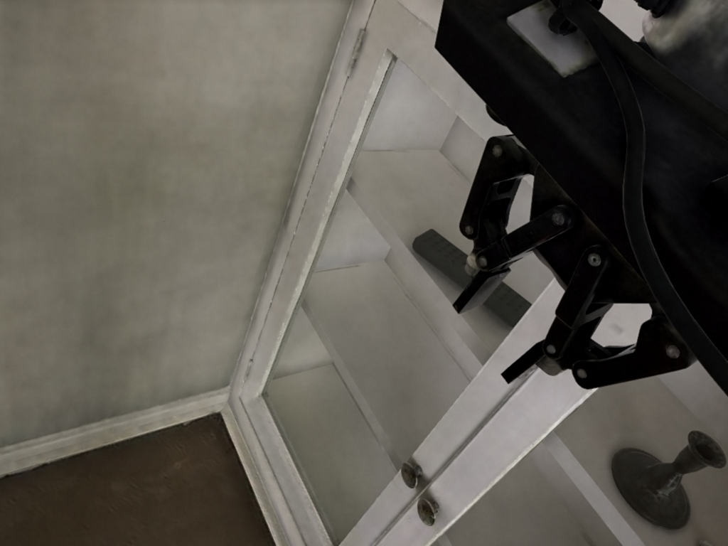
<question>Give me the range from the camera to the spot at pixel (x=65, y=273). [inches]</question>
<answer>33.7 inches</answer>
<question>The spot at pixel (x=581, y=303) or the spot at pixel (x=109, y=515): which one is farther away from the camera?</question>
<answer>the spot at pixel (x=109, y=515)</answer>
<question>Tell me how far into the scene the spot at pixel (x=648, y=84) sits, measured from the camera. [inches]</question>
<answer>6.0 inches</answer>
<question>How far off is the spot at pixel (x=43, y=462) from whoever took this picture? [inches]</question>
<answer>45.7 inches</answer>
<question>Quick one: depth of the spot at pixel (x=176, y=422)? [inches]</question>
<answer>52.0 inches</answer>
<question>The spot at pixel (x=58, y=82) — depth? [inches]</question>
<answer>25.5 inches</answer>
